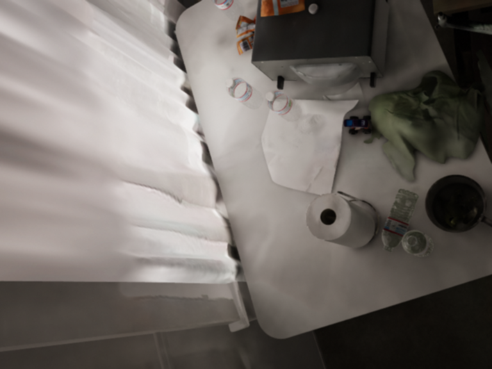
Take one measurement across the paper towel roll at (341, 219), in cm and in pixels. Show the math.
True size ≈ 11.7 cm
Edges: (330, 242), (350, 201)
Size in the image = √((350 − 330)² + (242 − 201)²) = 46 px
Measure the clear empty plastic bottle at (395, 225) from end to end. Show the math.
True size ≈ 17.8 cm
Edges: (386, 250), (409, 191)
Size in the image = √((409 − 386)² + (250 − 191)²) = 63 px
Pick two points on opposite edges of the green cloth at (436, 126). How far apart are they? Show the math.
True size ≈ 23.1 cm
Edges: (418, 85), (450, 156)
Size in the image = √((450 − 418)² + (156 − 85)²) = 78 px
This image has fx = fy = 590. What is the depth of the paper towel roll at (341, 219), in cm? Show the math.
Distance from the camera = focal length × true size / size in the image = 590 × 11.7 / 46 = 150.1 cm
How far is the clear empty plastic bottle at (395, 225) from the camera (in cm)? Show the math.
Distance from the camera = focal length × true size / size in the image = 590 × 17.8 / 63 = 166.7 cm
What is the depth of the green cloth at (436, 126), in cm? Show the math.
Distance from the camera = focal length × true size / size in the image = 590 × 23.1 / 78 = 174.7 cm
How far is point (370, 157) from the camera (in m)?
1.753
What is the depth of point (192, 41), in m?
2.087
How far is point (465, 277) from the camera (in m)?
1.592
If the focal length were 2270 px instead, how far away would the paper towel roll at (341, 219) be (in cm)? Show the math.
Distance from the camera = focal length × true size / size in the image = 2270 × 11.7 / 46 = 577.4 cm
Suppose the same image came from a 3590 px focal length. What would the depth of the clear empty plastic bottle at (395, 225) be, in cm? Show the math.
Distance from the camera = focal length × true size / size in the image = 3590 × 17.8 / 63 = 1014.3 cm
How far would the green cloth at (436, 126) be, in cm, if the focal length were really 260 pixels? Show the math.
Distance from the camera = focal length × true size / size in the image = 260 × 23.1 / 78 = 77.0 cm
